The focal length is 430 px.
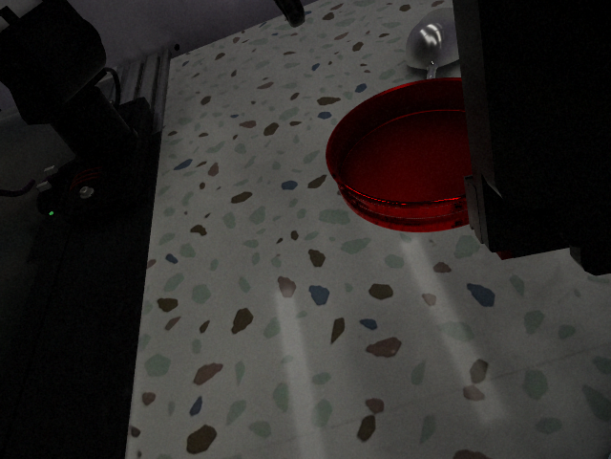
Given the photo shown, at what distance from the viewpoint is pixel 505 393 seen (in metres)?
0.219

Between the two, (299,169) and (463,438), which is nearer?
(463,438)

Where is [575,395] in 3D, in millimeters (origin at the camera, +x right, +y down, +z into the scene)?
(132, 81, 209)

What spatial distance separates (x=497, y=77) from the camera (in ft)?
0.151

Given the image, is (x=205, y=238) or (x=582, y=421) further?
(x=205, y=238)

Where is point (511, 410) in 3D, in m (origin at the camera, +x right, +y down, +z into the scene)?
(0.102, 0.090, 0.213)

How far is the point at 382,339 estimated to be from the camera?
0.258m

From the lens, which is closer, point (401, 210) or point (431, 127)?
point (401, 210)

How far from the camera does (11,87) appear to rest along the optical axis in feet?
1.223

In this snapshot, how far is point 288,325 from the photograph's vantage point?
0.284 meters

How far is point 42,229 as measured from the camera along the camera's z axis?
43.8cm

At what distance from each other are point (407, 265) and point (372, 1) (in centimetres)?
44.2

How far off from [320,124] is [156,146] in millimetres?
196

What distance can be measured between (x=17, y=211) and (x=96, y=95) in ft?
0.556

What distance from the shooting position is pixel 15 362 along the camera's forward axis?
12.84 inches

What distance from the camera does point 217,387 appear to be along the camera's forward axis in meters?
0.270

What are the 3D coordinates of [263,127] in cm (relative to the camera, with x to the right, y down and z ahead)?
(-4.5, -10.7, 45.3)

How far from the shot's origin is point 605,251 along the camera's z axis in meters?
0.060

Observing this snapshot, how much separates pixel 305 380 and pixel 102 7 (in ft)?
2.098

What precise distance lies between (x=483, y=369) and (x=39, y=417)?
287 mm

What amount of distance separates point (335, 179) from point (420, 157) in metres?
0.035

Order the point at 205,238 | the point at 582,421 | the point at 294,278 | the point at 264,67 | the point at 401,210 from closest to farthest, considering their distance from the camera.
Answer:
the point at 401,210
the point at 582,421
the point at 294,278
the point at 205,238
the point at 264,67

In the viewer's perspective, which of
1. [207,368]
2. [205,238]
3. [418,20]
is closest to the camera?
[207,368]
